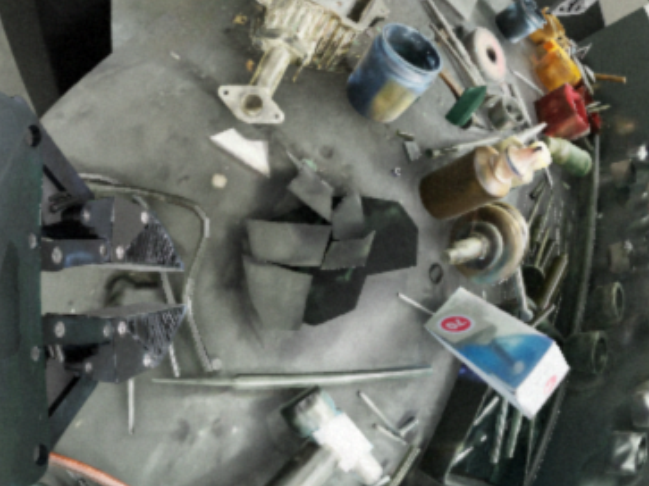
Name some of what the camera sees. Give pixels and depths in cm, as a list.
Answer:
- blue jar (392, 88): 33.8 cm
- black angular sheet (370, 236): 31.0 cm
- metal engine casing (315, 18): 31.2 cm
- hammer (310, 410): 26.1 cm

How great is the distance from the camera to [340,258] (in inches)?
11.83

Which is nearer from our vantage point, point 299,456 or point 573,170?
point 299,456

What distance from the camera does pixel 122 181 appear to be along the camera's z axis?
10.65 inches

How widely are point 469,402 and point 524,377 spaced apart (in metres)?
0.12

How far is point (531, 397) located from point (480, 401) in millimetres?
96

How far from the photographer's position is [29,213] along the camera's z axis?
6.1 cm

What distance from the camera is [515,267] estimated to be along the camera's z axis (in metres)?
0.36

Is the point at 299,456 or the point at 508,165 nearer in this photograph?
the point at 299,456

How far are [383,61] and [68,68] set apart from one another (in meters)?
0.56

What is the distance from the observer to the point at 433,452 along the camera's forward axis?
0.34 meters

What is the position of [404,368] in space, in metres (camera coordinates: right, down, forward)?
(0.079, 0.122, 0.345)

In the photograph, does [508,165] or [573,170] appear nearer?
[508,165]

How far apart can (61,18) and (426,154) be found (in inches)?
22.37

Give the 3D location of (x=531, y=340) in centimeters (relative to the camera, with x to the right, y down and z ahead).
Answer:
(17.1, 7.8, 26.8)

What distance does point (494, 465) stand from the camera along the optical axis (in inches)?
13.82

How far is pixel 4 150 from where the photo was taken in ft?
0.17

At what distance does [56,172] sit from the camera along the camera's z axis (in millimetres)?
92
